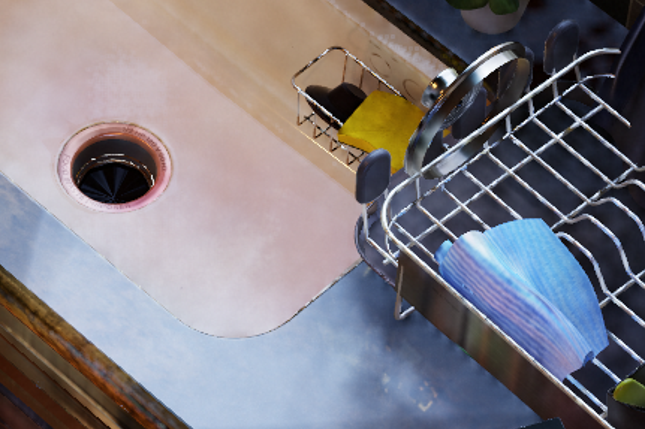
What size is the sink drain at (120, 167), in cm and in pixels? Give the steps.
Physical size ~ 11.4 cm
Endpoints: (58, 167), (170, 167)
Size in pixels = 170 - 58 = 112 px
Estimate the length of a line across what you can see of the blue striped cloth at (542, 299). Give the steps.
Physical size ~ 16.0 cm
Endpoints: (475, 231), (597, 354)
Size in pixels = sqrt((597 - 475)**2 + (354 - 231)**2) = 173 px
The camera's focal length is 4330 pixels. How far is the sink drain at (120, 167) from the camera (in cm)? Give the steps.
Distance from the camera = focal length * physical size / size in pixels = 4330 * 11.4 / 112 = 440.7 cm
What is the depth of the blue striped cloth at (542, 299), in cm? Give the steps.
Distance from the camera = focal length * physical size / size in pixels = 4330 * 16.0 / 173 = 400.5 cm
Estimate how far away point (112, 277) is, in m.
4.041
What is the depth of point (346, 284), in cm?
402.3
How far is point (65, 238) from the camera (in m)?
4.068
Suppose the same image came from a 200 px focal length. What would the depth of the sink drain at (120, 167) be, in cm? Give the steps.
Distance from the camera = focal length * physical size / size in pixels = 200 * 11.4 / 112 = 20.4 cm
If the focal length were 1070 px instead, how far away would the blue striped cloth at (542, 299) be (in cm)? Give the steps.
Distance from the camera = focal length * physical size / size in pixels = 1070 * 16.0 / 173 = 99.0 cm
